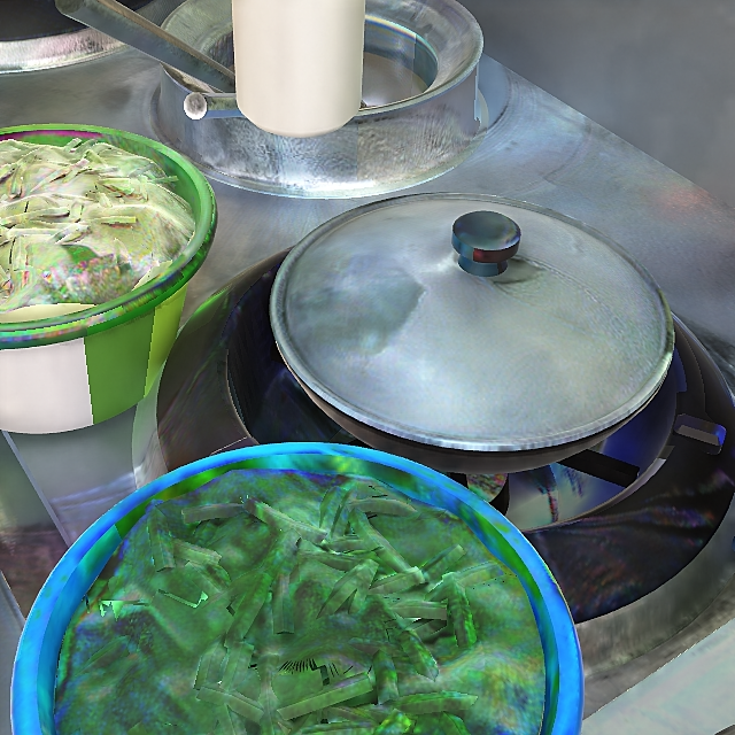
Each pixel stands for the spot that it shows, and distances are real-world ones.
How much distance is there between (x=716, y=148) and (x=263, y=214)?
40.5cm

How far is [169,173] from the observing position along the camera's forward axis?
73.0 centimetres

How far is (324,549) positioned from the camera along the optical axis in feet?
1.59

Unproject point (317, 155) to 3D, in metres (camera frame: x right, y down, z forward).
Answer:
(-0.044, -0.185, 0.908)

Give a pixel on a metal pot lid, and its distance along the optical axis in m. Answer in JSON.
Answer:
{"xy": [457, 369], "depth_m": 0.578}

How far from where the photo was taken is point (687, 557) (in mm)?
600

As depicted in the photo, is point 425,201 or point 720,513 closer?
point 720,513

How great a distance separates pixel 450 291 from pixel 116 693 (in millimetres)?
296

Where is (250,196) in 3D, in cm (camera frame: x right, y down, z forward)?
(-10.3, -15.0, 91.8)

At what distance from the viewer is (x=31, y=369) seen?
2.054ft

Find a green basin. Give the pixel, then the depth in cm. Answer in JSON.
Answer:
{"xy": [105, 343], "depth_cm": 63.3}

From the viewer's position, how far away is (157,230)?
649mm

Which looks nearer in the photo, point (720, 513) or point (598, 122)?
point (720, 513)

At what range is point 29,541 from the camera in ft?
2.14

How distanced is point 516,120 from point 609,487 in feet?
1.50

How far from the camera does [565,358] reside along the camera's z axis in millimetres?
588

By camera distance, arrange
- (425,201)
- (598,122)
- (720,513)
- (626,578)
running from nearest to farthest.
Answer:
1. (626,578)
2. (720,513)
3. (425,201)
4. (598,122)

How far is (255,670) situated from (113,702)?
2.33 inches

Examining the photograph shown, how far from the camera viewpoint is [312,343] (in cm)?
60.8
